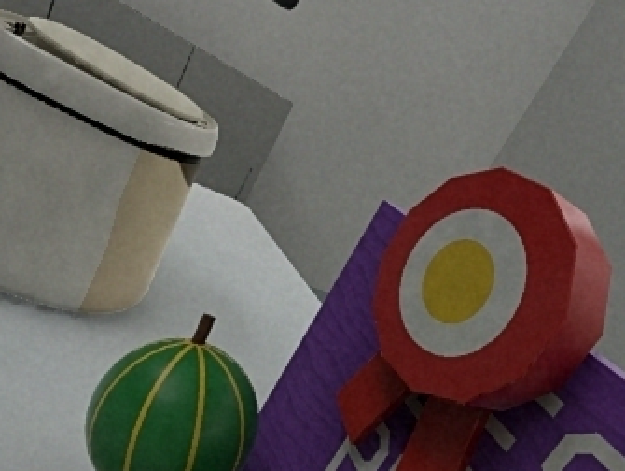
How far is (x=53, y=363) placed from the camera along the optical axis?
242 millimetres

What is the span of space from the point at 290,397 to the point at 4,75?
20.8cm

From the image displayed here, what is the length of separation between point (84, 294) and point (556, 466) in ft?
0.882

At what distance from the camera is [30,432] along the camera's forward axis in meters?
0.198

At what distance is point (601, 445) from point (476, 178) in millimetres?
47

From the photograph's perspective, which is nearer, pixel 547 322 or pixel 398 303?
pixel 547 322

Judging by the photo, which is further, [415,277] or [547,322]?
[415,277]

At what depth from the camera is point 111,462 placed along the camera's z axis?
0.100 meters

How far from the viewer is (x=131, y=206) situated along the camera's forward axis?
275 millimetres

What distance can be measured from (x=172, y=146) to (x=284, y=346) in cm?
18.4

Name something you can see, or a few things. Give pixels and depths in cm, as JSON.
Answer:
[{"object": "rosette", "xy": [515, 290], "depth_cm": 7.4}, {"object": "cream container", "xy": [17, 191], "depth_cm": 25.8}]

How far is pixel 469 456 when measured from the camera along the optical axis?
0.270 ft

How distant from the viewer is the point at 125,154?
0.262 m

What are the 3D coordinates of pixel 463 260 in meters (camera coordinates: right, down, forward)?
(0.026, 0.005, 0.084)

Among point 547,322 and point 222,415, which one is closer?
point 547,322

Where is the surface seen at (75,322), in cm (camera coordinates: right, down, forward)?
(-13.2, 5.3, 28.3)

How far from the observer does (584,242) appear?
7.3cm

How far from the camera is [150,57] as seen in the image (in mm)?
1726
